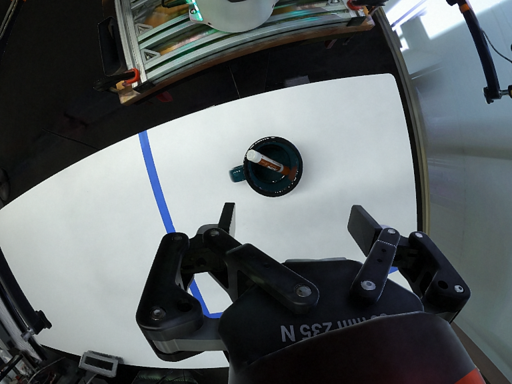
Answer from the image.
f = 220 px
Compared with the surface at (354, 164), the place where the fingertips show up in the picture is lower.
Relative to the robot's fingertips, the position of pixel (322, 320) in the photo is lower.
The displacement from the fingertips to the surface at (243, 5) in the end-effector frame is 4.7 centimetres to the left, 24.3 centimetres up and 20.1 centimetres forward.
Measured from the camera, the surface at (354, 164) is 46.8 centimetres away.
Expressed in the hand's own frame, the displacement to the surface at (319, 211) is 11.5 centimetres to the right, 15.0 centimetres down and 28.0 centimetres forward.
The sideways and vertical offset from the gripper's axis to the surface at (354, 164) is 19.4 centimetres to the right and 4.5 centimetres down.
